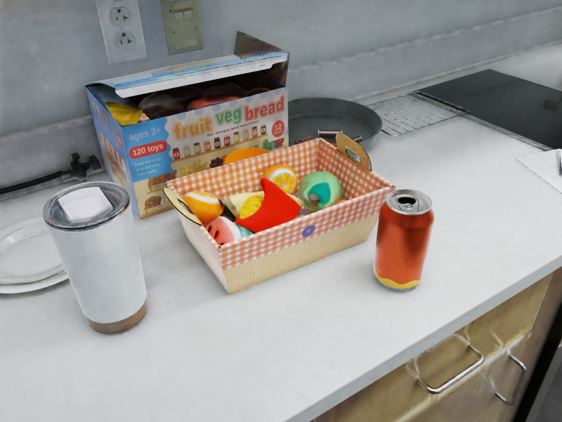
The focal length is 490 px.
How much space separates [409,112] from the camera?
1105 mm

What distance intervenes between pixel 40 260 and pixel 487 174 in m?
0.740

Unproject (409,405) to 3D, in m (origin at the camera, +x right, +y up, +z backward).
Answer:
(0.177, -0.269, -0.682)

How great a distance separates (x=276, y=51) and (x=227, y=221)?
1.082 ft

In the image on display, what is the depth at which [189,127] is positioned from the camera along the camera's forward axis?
0.747m

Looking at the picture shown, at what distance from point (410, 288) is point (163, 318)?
0.315 meters

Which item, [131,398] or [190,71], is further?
[190,71]

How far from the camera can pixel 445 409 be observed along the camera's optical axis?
778 mm

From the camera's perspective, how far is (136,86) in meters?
0.683

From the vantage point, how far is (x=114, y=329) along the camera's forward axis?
578 mm

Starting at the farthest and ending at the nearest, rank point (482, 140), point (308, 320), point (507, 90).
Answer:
point (507, 90)
point (482, 140)
point (308, 320)

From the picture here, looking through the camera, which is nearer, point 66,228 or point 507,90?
point 66,228

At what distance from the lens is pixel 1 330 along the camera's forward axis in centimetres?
59.4

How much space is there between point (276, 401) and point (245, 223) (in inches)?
9.41

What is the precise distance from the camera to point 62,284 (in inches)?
25.93

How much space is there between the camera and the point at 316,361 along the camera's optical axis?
54.8 centimetres

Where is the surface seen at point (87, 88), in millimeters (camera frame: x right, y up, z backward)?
(-320, 203, -815)
